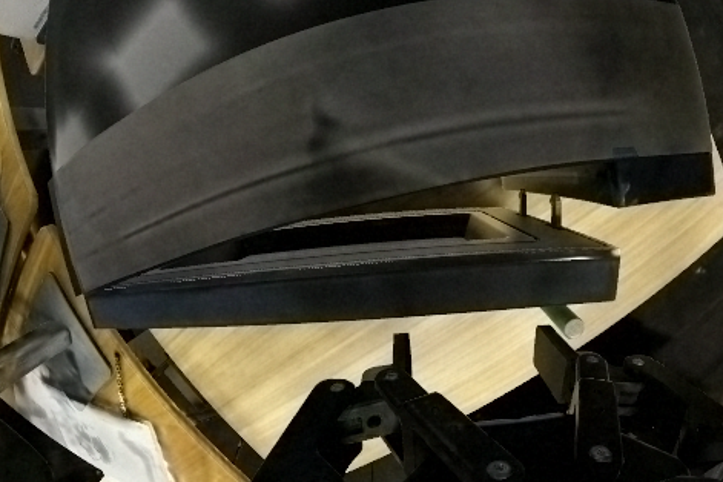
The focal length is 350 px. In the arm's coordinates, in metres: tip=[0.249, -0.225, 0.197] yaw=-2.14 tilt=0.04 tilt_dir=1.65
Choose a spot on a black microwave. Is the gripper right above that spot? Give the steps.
Black microwave: pixel (376, 3)
Where the gripper would land: (436, 244)
Gap right in the image ~ -0.039 m
Gap up in the image ~ 0.171 m
Image right, in the arm's axes = (cos(yaw), sin(yaw)) = (cos(-2.14), sin(-2.14)) = (-0.539, -0.842)
Image up, in the arm's axes = (-sin(yaw), cos(yaw)) = (0.842, -0.539)
Move = gap right * image right + gap up * image up = -0.039 * (-0.539, -0.842) + 0.171 * (0.842, -0.539) = (0.165, -0.059) m
Goal = tip + move = (0.249, -0.225) + (0.165, -0.059) = (0.414, -0.284) m
Distance to move = sqrt(0.165**2 + (-0.059)**2) = 0.175 m
Lined up (within 0.02 m)? 0.175 >= 0.02, so no
